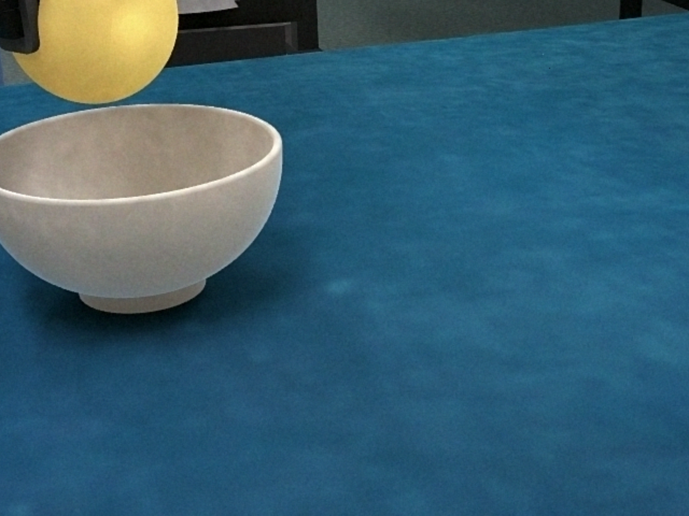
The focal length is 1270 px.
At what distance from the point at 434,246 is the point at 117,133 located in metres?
0.14

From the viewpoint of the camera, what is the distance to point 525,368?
1.445 feet

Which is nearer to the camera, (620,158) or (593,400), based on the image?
(593,400)

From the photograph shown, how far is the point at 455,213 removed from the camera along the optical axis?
22.72 inches

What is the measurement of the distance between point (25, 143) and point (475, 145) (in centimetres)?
24.7

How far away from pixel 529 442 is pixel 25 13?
22.9 centimetres

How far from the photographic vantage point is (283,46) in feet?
3.12

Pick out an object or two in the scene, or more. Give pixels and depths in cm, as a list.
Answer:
- white bowl (185, 176): 54.4 cm

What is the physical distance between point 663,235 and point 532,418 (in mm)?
167

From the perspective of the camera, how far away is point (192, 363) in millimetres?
451

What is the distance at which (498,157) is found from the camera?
0.65m

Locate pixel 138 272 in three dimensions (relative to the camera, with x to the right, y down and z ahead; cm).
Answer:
(-7.4, 0.5, 45.5)

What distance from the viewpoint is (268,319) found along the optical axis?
482 mm

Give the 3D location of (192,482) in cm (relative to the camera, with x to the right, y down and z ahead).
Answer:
(-4.6, 6.8, 38.2)

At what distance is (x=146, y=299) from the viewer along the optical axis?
0.49 meters

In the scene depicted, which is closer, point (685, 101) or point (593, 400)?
point (593, 400)

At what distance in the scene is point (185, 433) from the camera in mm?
408

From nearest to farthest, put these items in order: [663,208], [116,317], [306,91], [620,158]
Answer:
[116,317], [663,208], [620,158], [306,91]
